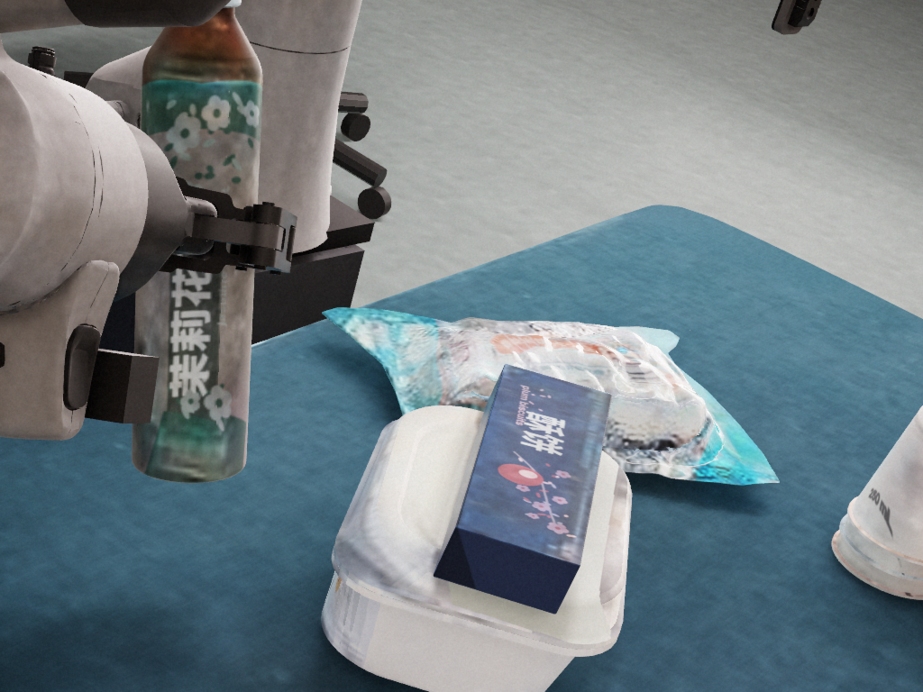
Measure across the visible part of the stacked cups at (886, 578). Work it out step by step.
True size ≈ 6.2 cm
Edge pixels: (831, 543), (920, 600)
Apparent size = √((920 - 831)² + (600 - 543)²) = 106 px
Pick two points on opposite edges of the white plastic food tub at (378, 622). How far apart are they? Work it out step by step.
True size ≈ 11.9 cm
Edge pixels: (324, 603), (559, 674)
Apparent size = √((559 - 324)² + (674 - 603)²) = 245 px
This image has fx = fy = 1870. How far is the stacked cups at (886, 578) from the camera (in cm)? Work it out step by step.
Distance = focal length · true size / apparent size = 1870 · 6.2 / 106 = 109.4 cm
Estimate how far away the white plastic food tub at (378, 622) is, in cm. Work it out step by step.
Distance = focal length · true size / apparent size = 1870 · 11.9 / 245 = 90.8 cm
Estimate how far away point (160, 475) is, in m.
0.844
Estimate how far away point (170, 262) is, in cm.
76.2
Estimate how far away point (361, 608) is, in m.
0.871
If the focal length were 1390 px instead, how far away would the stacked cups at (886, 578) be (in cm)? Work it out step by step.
Distance = focal length · true size / apparent size = 1390 · 6.2 / 106 = 81.3 cm
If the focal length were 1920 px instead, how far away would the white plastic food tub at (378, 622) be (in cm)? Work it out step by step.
Distance = focal length · true size / apparent size = 1920 · 11.9 / 245 = 93.3 cm
